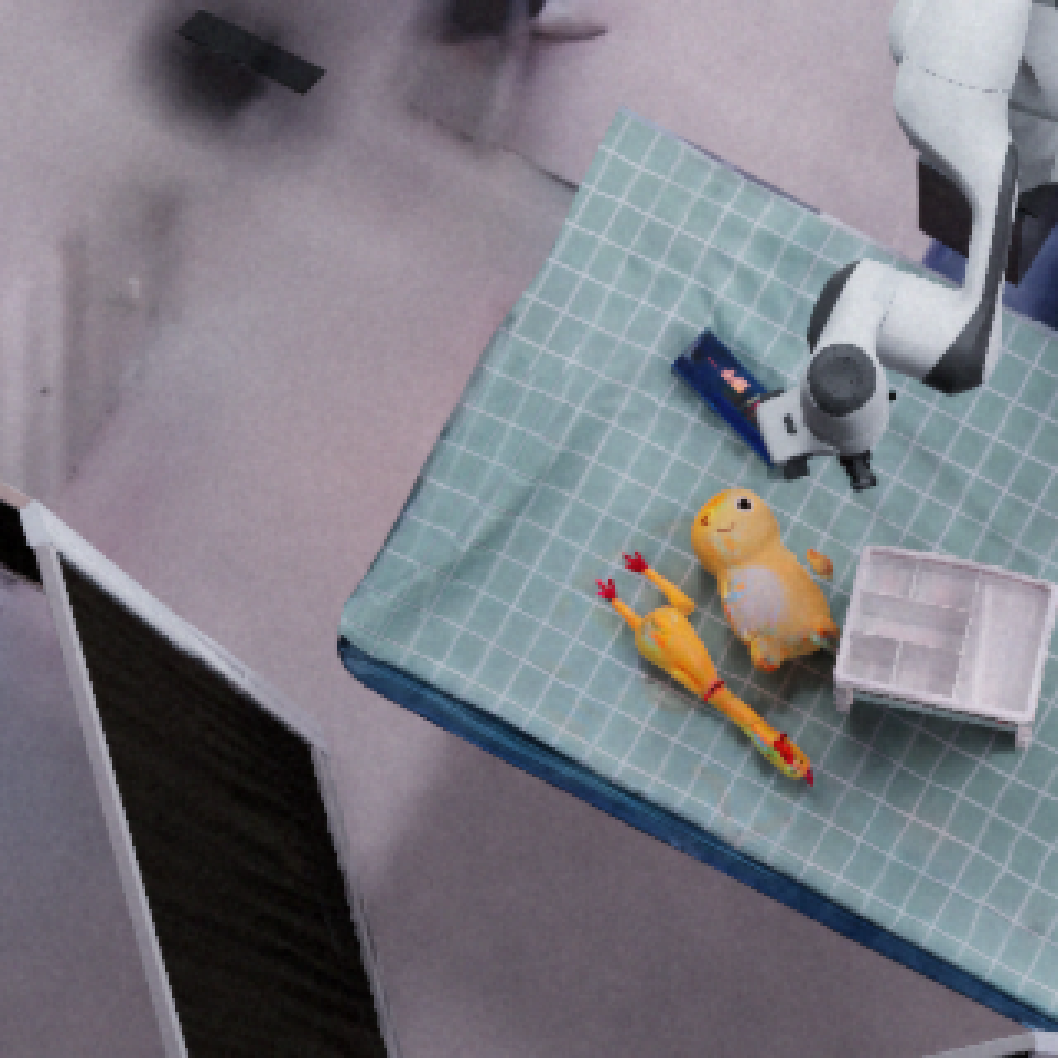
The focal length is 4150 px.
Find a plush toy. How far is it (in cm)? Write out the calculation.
Pixel: (791, 600)
Endpoints: (710, 499), (803, 654)
Size in the image = √((803 − 710)² + (654 − 499)²) = 181 px
Real size ≈ 20.0 cm
Depth = focal length × real size / size in the image = 4150 × 20.0 / 181 = 458.6 cm
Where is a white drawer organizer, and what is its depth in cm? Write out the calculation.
Pixel: (934, 649)
Endpoints: (846, 622), (1044, 664)
Size in the image = √((1044 − 846)² + (664 − 622)²) = 202 px
Real size ≈ 22.1 cm
Depth = focal length × real size / size in the image = 4150 × 22.1 / 202 = 454.0 cm
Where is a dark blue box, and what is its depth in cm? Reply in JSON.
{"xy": [729, 375], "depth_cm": 465.9}
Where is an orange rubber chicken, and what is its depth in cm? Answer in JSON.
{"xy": [666, 646], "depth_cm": 459.0}
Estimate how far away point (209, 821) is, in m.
4.20
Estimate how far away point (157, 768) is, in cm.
394.3
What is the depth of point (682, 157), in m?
4.74
